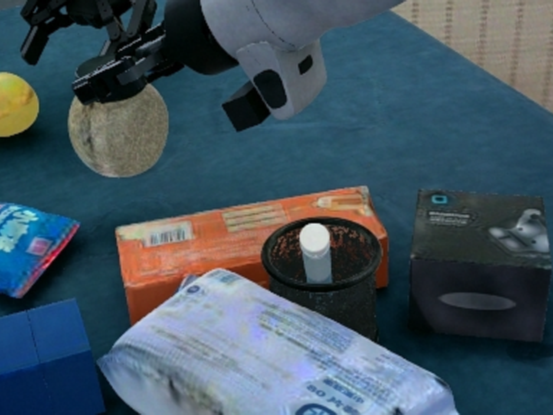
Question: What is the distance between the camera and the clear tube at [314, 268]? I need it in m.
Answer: 0.597

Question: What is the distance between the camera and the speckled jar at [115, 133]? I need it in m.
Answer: 0.766

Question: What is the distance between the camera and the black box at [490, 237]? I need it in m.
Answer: 0.694

